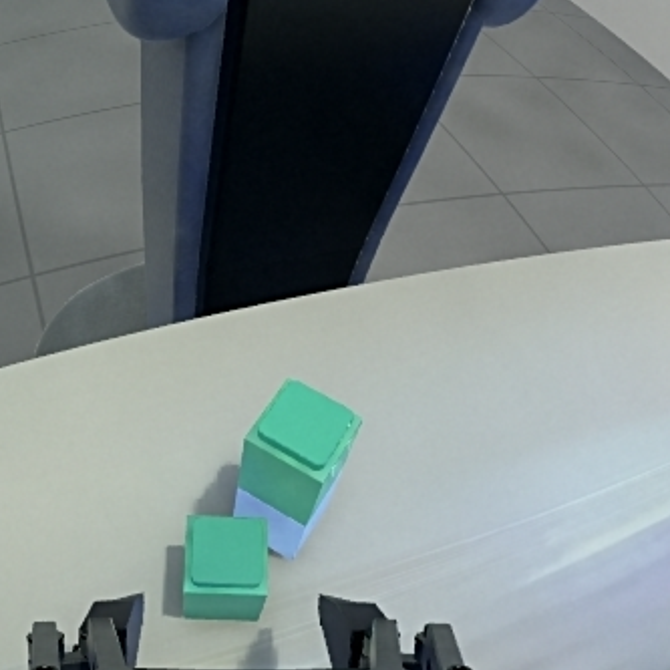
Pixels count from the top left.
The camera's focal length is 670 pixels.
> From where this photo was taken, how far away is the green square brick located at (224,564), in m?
0.231
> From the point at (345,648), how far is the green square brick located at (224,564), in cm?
7.6
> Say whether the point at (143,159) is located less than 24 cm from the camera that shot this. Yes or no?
No.
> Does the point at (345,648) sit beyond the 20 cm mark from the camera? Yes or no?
No.
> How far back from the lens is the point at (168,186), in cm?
50.4
